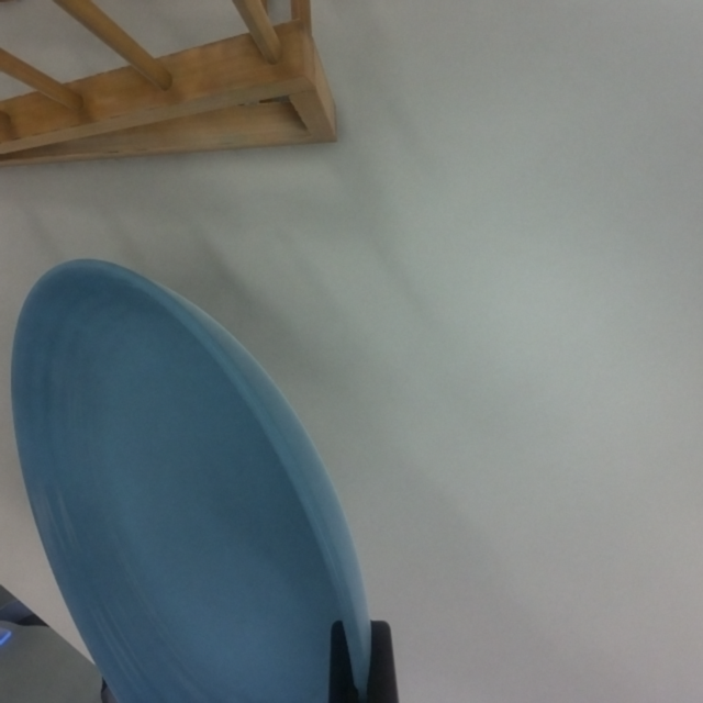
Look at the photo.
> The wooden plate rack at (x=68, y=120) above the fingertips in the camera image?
yes
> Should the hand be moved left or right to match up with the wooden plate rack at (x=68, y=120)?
left
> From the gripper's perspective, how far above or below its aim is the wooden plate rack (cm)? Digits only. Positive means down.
-16.8
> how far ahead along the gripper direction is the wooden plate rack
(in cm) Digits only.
15.9
